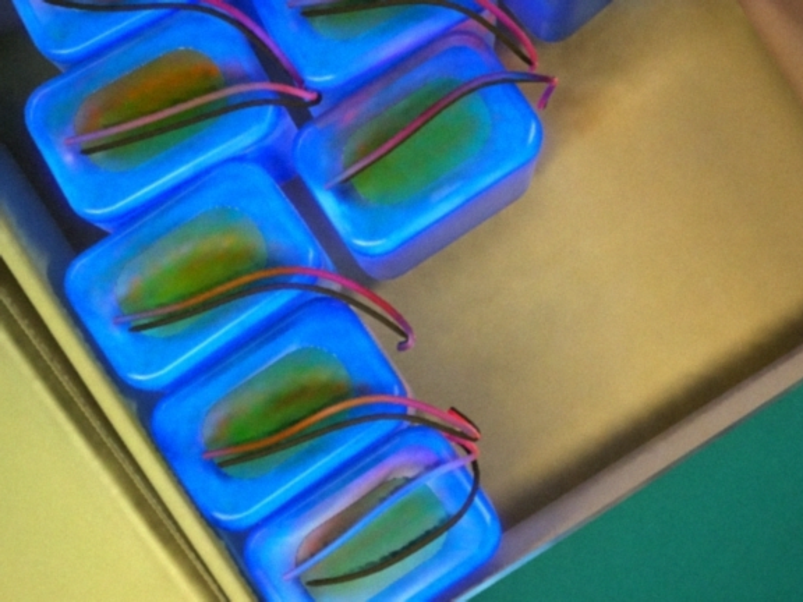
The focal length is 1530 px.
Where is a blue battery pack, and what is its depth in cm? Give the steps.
Pixel: (234, 220)
Edge pixels: (124, 380), (323, 249)
Apparent size = √((323 − 124)² + (380 − 249)²) = 238 px
True size ≈ 5.7 cm
Depth = focal length × true size / apparent size = 1530 × 5.7 / 238 = 36.6 cm
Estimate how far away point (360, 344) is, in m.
0.371
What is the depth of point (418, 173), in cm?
37.6
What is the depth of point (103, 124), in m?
0.373
